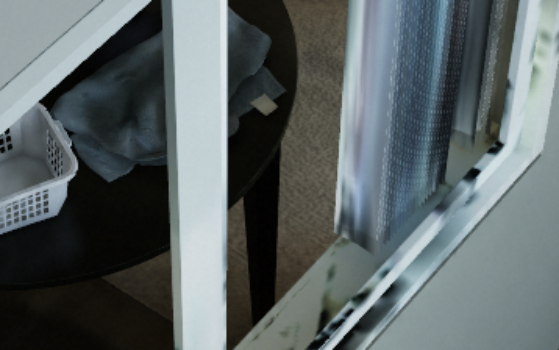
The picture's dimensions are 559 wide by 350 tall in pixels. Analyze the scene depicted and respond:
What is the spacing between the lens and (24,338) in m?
4.44

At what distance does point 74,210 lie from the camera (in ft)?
12.14

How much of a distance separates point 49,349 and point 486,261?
1148mm

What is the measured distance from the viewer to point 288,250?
4611 mm

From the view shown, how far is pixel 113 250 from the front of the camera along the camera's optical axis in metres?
3.64

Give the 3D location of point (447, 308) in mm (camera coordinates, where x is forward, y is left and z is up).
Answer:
(3638, -294, -234)

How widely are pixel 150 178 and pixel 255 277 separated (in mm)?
600

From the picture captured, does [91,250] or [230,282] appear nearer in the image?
[91,250]

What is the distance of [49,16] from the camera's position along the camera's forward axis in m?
2.05

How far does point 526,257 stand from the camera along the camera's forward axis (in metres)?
3.90

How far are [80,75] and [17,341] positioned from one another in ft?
2.55

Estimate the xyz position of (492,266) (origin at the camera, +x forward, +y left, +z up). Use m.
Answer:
(3.744, -0.384, -0.164)

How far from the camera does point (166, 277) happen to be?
455.6cm

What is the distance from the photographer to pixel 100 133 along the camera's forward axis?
149.82 inches

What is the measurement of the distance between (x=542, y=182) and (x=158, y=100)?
0.72 meters

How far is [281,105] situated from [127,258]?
0.46m

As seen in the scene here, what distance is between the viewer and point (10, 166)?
12.332ft

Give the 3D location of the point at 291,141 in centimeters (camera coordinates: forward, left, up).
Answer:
(482.0, -2.7, 7.8)

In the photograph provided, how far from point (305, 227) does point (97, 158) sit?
3.194 feet
